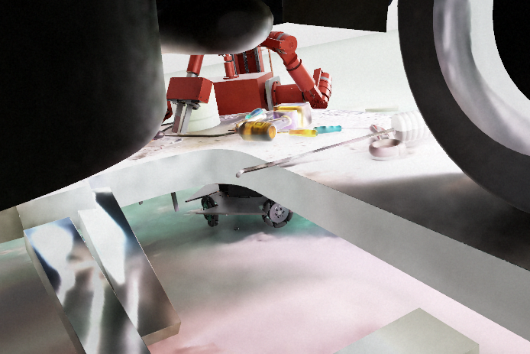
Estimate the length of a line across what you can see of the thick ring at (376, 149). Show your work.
Actual span ~ 8.6 cm
Edges: (368, 148), (405, 148)
Span in the image = 405 - 368 = 37 px
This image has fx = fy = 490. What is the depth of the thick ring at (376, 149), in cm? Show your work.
Distance from the camera = focal length * actual span / span in the image = 490 * 8.6 / 37 = 113.9 cm
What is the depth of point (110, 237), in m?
1.245
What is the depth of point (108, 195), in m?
1.353
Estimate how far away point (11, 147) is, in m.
0.422
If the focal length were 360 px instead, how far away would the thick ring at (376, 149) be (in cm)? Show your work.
Distance from the camera = focal length * actual span / span in the image = 360 * 8.6 / 37 = 83.7 cm
